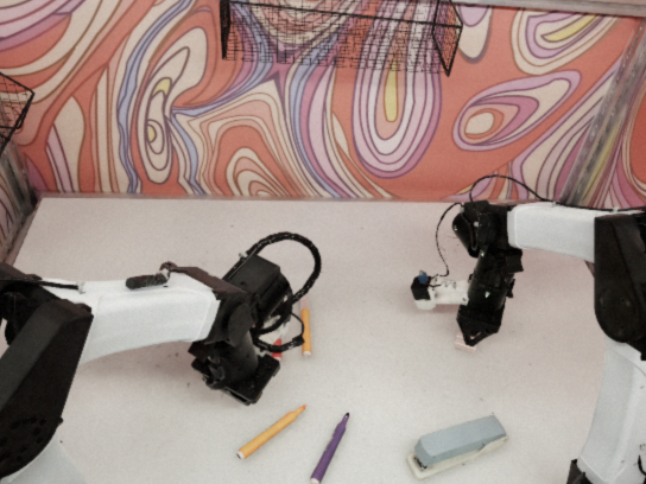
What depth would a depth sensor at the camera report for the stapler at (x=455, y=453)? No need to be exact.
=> 77 centimetres
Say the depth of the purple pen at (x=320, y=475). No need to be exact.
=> 77 centimetres
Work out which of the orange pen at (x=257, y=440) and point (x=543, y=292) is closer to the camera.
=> the orange pen at (x=257, y=440)
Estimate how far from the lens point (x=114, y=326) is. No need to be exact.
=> 47 centimetres
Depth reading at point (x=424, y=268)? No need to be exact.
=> 110 centimetres
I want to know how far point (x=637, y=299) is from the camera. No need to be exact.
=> 51 centimetres
